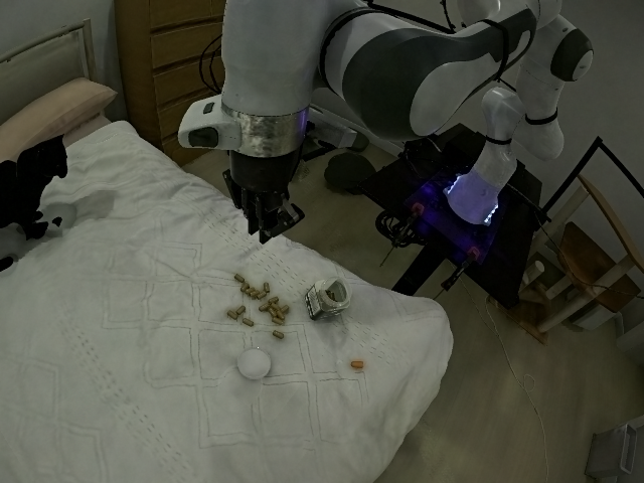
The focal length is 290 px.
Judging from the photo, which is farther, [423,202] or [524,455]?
[524,455]

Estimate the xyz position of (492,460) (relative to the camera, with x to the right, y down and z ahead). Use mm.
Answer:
(873, 1120, 1014)

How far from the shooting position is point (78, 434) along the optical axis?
0.337 metres

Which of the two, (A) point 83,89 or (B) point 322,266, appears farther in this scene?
(A) point 83,89

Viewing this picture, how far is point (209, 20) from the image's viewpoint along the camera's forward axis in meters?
1.287

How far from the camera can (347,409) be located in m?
0.533

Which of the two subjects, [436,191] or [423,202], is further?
[436,191]

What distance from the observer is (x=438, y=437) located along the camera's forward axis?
1089 millimetres

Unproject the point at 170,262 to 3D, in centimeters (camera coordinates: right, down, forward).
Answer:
(-36.9, 5.0, 64.5)

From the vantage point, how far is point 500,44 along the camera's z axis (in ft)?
0.603

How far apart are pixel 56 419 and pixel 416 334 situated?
0.823 metres

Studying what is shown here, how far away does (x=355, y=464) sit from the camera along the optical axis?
48.9cm

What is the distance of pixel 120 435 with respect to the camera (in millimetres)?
376

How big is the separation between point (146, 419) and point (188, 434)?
0.297 ft

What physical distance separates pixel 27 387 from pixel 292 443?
0.588 meters

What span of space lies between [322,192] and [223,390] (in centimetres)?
160.3

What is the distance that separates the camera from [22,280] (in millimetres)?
463
